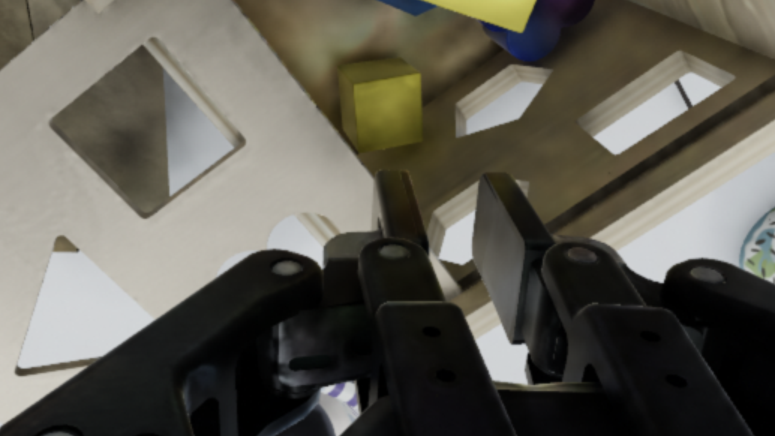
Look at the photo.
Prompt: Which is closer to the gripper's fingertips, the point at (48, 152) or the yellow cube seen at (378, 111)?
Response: the point at (48, 152)

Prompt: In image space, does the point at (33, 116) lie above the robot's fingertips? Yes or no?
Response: yes

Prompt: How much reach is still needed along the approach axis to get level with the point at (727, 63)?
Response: 6.1 cm

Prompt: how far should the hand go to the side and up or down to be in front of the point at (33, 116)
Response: 9.7 cm left; 1.7 cm up

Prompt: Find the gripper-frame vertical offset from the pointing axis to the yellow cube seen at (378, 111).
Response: 1.6 cm down

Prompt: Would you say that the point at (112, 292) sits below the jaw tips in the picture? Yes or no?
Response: yes

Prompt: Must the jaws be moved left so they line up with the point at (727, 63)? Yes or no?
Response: no

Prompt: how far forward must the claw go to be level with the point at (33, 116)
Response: 1.8 cm

